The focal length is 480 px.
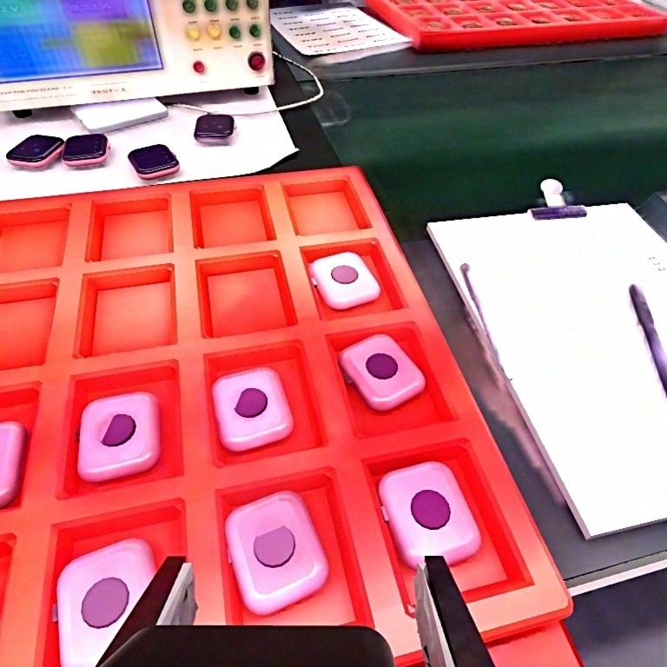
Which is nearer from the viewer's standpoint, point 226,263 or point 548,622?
point 548,622

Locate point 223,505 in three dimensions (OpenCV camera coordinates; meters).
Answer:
(-0.050, 0.079, 0.220)

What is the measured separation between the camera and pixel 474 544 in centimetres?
21.0

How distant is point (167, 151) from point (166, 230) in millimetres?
119

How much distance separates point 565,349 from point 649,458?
9.2 cm

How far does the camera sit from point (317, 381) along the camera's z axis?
0.852 feet

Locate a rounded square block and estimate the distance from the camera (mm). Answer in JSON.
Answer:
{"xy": [125, 449], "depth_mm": 231}

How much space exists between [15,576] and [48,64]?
1.493 feet

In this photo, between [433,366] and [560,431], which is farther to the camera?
[560,431]

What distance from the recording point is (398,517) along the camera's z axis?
21.6cm

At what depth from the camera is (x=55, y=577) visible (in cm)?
19.8

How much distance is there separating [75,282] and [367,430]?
0.203m

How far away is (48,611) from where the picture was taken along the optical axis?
189mm

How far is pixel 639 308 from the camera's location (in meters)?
0.379

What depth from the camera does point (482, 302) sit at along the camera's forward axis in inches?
14.98

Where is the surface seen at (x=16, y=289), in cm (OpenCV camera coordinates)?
(-19.8, -2.7, 29.9)

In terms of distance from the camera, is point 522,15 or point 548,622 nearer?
point 548,622

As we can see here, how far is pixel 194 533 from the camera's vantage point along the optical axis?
20.7cm
